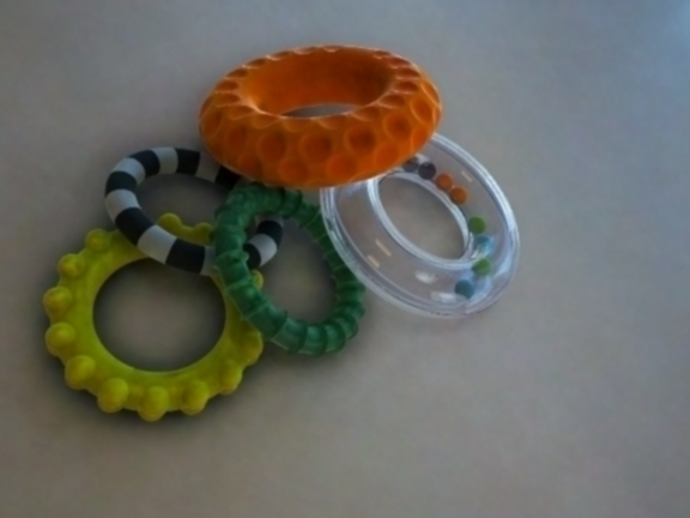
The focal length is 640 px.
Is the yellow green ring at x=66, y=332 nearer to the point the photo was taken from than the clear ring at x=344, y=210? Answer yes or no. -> yes
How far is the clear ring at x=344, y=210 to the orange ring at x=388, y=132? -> 30 mm
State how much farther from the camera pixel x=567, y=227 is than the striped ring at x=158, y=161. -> 66 mm
